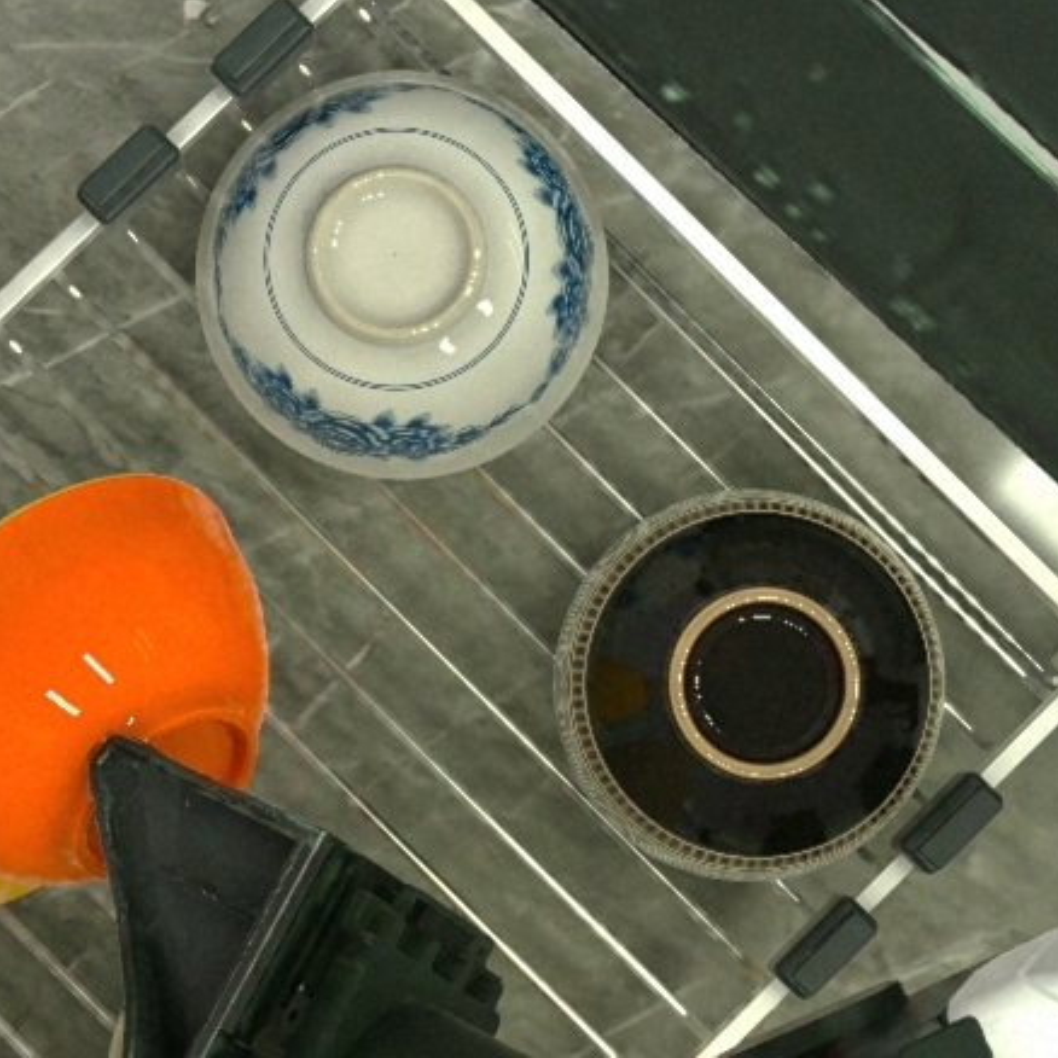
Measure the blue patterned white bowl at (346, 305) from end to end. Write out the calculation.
True span: about 11.9 cm
Edge pixels: (257, 420), (546, 130)
Span in pixels = sqrt((546 - 257)^2 + (420 - 130)^2) = 409 px
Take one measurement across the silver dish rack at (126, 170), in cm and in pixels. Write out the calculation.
True span: about 30.6 cm
Edge pixels: (77, 200), (848, 961)
Span in pixels = sqrt((848 - 77)^2 + (961 - 200)^2) = 1083 px
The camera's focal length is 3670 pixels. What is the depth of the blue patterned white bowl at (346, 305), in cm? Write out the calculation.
Distance from the camera = focal length * true span / span in pixels = 3670 * 11.9 / 409 = 106.8 cm
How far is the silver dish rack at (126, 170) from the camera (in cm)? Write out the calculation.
Distance from the camera = focal length * true span / span in pixels = 3670 * 30.6 / 1083 = 103.7 cm
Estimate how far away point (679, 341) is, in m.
1.125
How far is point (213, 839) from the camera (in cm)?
86.4
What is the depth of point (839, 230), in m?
1.128
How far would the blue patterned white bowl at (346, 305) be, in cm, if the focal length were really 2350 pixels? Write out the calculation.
Distance from the camera = focal length * true span / span in pixels = 2350 * 11.9 / 409 = 68.4 cm
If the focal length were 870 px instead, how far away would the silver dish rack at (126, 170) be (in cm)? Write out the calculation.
Distance from the camera = focal length * true span / span in pixels = 870 * 30.6 / 1083 = 24.6 cm
